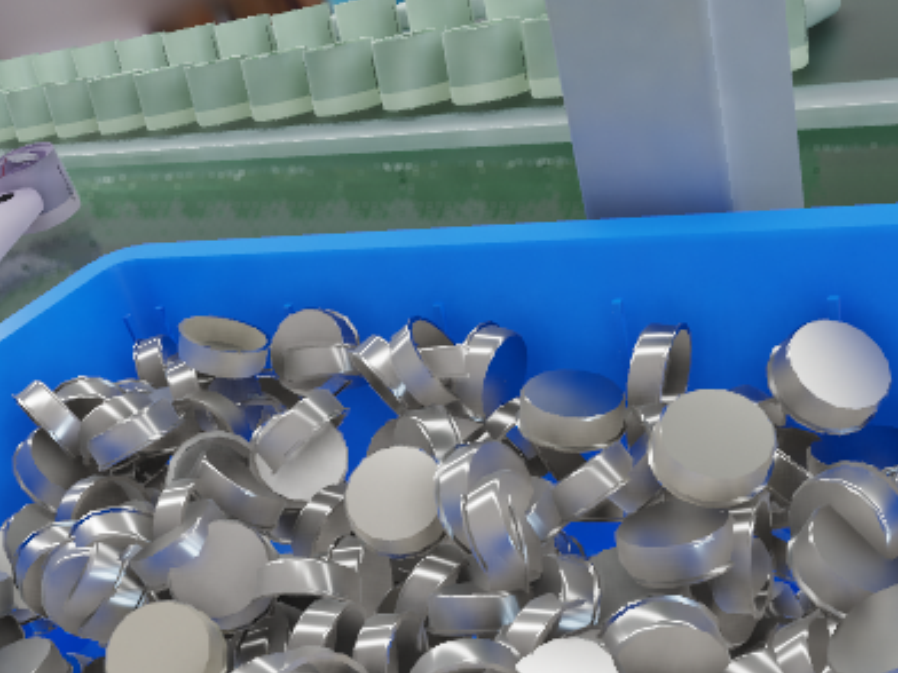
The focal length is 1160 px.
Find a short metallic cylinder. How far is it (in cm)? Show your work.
Position in the image: (411, 525)
Edge pixels: (387, 446), (399, 560)
Apparent size = sqrt((399 - 387)**2 + (560 - 446)**2) = 115 px
True size ~ 2.5 cm
Depth = focal length * true size / apparent size = 1160 * 2.5 / 115 = 25.2 cm
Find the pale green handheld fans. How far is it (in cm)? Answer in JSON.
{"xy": [230, 74], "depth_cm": 109.2}
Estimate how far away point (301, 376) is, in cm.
31.0
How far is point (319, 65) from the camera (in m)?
0.989
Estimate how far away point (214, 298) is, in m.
0.346
